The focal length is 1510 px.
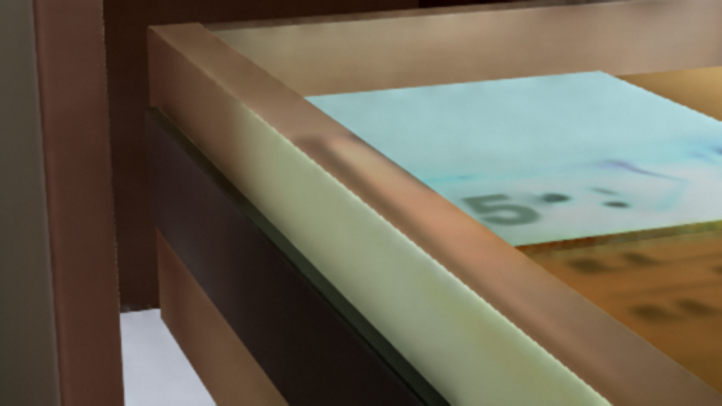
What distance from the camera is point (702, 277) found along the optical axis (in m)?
0.27

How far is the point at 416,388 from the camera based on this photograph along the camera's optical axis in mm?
236

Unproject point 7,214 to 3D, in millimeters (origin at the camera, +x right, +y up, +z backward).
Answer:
(-111, -4, -474)

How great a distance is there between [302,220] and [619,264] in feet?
0.20

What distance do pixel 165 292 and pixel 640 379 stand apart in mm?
257

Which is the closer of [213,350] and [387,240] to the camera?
[387,240]

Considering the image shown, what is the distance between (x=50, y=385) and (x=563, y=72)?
17.5 centimetres

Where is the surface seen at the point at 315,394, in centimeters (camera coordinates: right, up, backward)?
(-0.9, -3.6, -28.5)

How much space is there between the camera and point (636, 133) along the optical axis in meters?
0.36

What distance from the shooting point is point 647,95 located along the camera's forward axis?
1.290 feet

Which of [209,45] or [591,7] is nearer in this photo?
[209,45]

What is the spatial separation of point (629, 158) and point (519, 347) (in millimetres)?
139

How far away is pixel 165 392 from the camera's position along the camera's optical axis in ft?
2.54

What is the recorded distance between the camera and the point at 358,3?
35.12 inches

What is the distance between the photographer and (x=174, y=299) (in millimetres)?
420

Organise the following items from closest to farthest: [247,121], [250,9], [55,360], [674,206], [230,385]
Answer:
[674,206] → [247,121] → [230,385] → [55,360] → [250,9]

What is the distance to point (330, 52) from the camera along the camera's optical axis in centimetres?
42.5

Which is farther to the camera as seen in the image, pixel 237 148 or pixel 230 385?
pixel 230 385

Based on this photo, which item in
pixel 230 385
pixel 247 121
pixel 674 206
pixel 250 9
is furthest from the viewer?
pixel 250 9

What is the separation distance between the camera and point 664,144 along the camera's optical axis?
0.35 m

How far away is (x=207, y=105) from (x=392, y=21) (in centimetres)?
8.8

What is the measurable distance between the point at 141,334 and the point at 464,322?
0.56 metres

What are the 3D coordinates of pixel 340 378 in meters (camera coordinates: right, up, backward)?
(-0.004, -0.031, -0.269)
